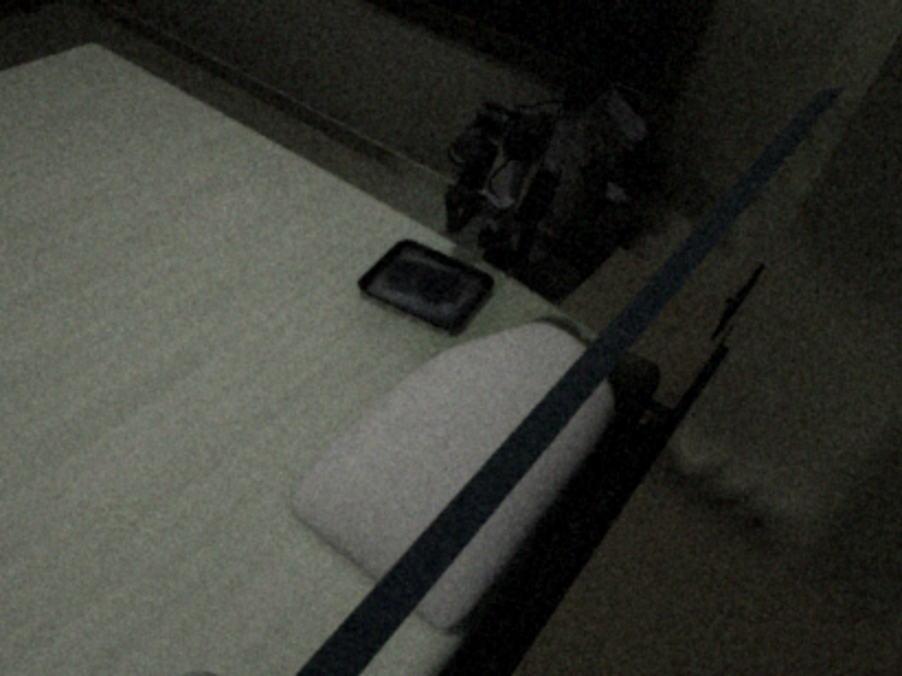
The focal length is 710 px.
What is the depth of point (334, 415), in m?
1.316
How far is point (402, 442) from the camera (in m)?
1.149
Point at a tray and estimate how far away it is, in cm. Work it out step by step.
Pixel: (400, 284)
Edge pixels: (378, 261), (476, 306)
Span in pixels = √((476 − 378)² + (306 − 261)²) = 108 px
Physical span ≈ 24.7 cm
Distance from the camera = focal length × physical span ÷ span in pixels = 710 × 24.7 ÷ 108 = 162.4 cm
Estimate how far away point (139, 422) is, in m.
1.258
